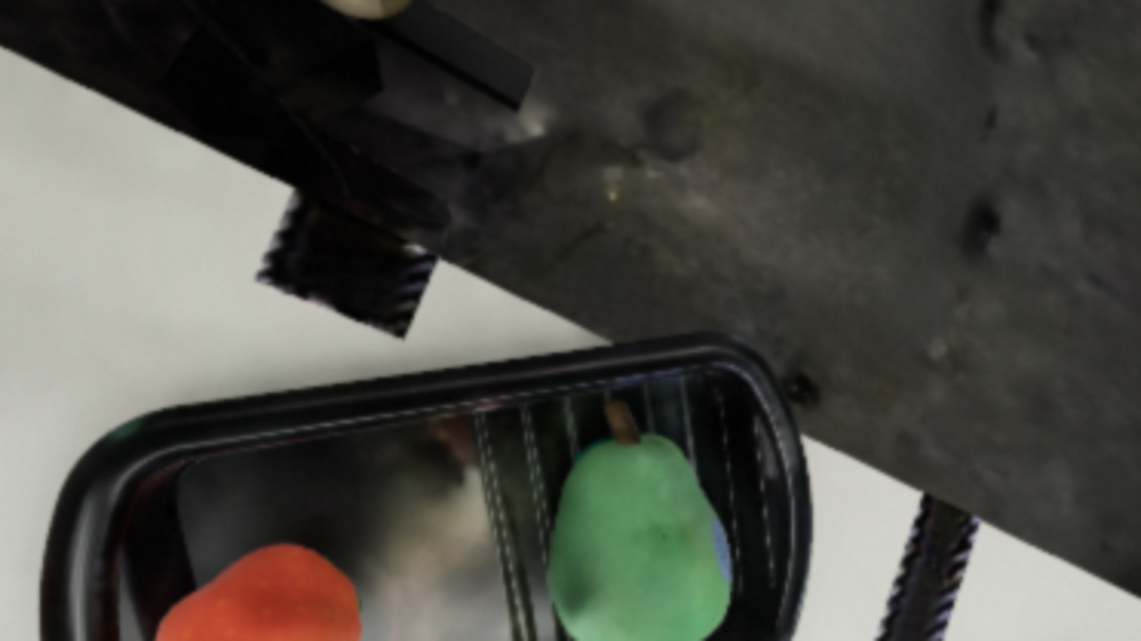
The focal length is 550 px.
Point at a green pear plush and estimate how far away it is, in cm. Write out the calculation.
Pixel: (642, 532)
Endpoints: (555, 527), (720, 527)
Span in pixels = 720 − 555 = 165 px
Real span ≈ 6.2 cm
Depth = focal length × real span / span in pixels = 550 × 6.2 / 165 = 20.7 cm
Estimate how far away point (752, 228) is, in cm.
111.8
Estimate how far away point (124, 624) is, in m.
0.16
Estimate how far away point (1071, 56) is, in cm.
141.8
